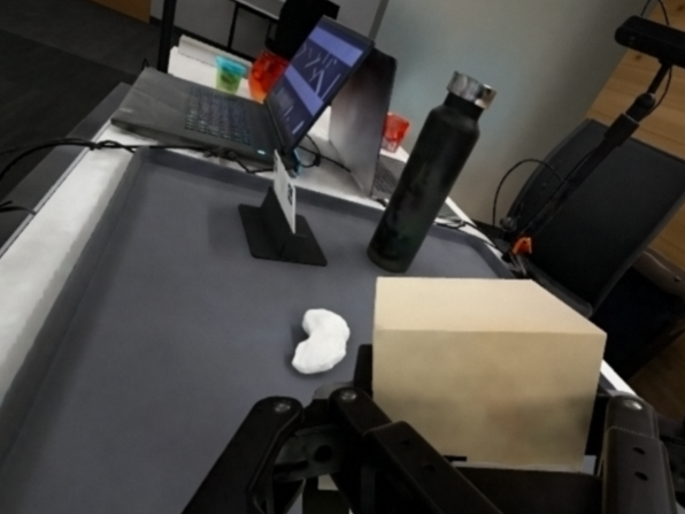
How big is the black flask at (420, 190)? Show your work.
Real span ~ 24.4 cm
Edges: (382, 268), (466, 100)
Apparent span = sqrt((466 - 382)**2 + (268 - 100)**2) = 188 px
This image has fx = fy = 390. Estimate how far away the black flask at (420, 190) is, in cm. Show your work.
Distance = focal length * real span / apparent span = 390 * 24.4 / 188 = 50.6 cm
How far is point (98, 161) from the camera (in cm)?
50.7
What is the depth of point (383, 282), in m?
0.17
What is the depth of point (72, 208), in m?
0.41
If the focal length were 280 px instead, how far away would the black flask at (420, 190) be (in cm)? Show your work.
Distance = focal length * real span / apparent span = 280 * 24.4 / 188 = 36.3 cm
